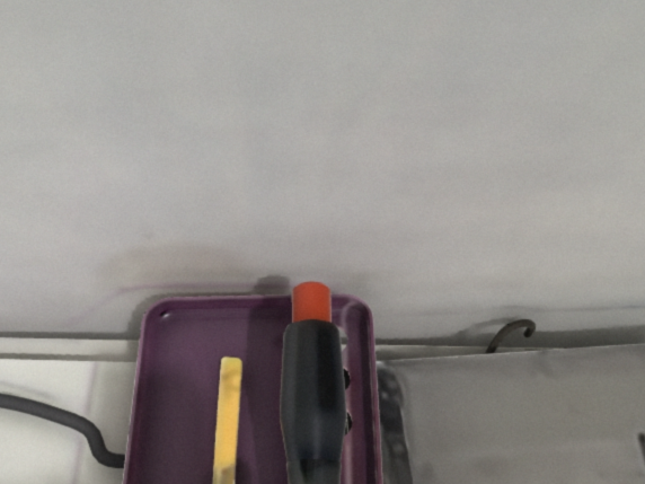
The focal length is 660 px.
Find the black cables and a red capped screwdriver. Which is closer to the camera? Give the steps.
Black cables: at (10, 399), depth ≈ 21.6 cm
Red capped screwdriver: at (303, 371), depth ≈ 16.6 cm
Depths: 16.6 < 21.6
Closer: red capped screwdriver
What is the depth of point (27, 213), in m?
0.186
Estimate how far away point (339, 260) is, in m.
0.208
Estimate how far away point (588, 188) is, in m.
0.172
